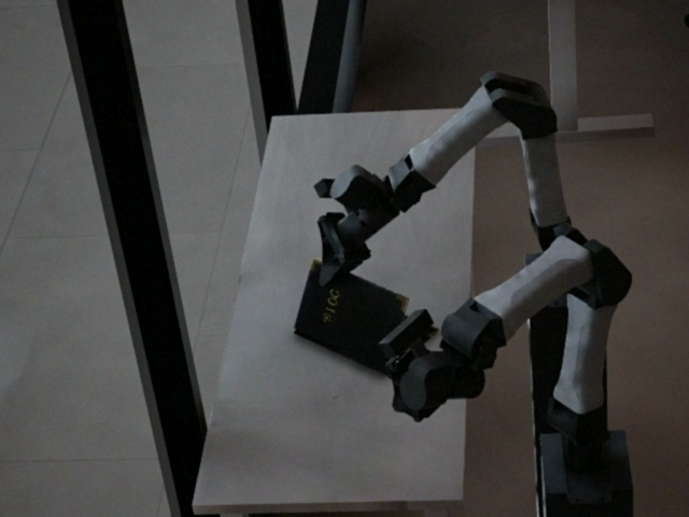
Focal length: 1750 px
Which is farther away in this picture, the black folder at pixel (x=357, y=301) or the spot at pixel (x=510, y=429)? Answer: Farther: the spot at pixel (x=510, y=429)
Looking at this photo, would you say the spot at pixel (x=247, y=312) is nearer to the camera than the spot at pixel (x=627, y=350)? Return a boolean. Answer: true
If you measured straight from the black folder at pixel (x=357, y=301) to the spot at pixel (x=247, y=312) with a ruler, what would you get? Round it. Answer: 1 ft
The spot at pixel (x=670, y=164) — depth? Round it. Answer: Estimated at 16 ft.
What depth would a depth sensor at the camera report for the spot at pixel (x=242, y=273)? Round it. Answer: 11 ft, roughly.
At what distance from the camera does the spot at pixel (x=285, y=341) appear? Round it. Answer: 11 ft or so.
What's the depth of the spot at pixel (x=265, y=229) in this frame? Round it. Answer: Somewhere near 12 ft.
distance from the spot at pixel (x=627, y=350) to the spot at pixel (x=265, y=229)? Round it. Answer: Looks like 4 ft.
